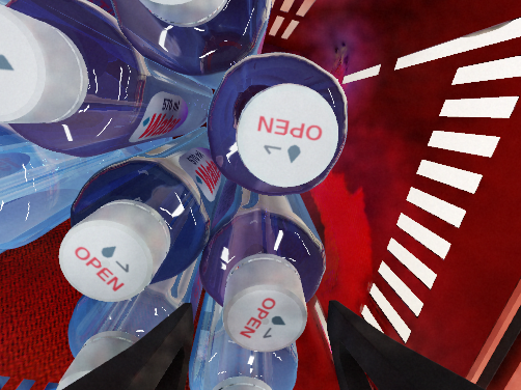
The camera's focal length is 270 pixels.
Gripper needs to go left or right to reach pixel (437, 105)?

Right

What's the lateral misalignment of pixel (428, 132) relative to the jaws? Roughly is fine.

8 centimeters right

Measured only along the gripper's pointing direction, how far away from the fingertips is pixel (428, 132)? Roughly is fine.

About 4 centimeters

Pixel (437, 105): how far in front of the fingers, along the direction the hand points? Roughly is fine.

About 4 centimeters

